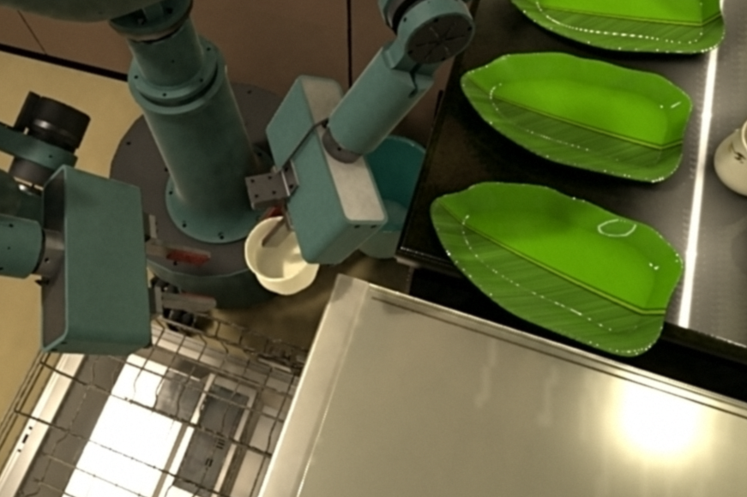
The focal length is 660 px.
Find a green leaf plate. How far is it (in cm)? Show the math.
Location: (599, 5)
Edge pixels: (510, 0), (720, 8)
Size in pixels = sqrt((720 - 510)^2 + (8 - 0)^2) = 210 px
Real size ≈ 24.1 cm
Depth = focal length * real size / size in pixels = 660 * 24.1 / 210 = 75.7 cm
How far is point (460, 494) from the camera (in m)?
0.601
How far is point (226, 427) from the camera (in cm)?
129.2
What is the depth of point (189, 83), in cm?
101.4
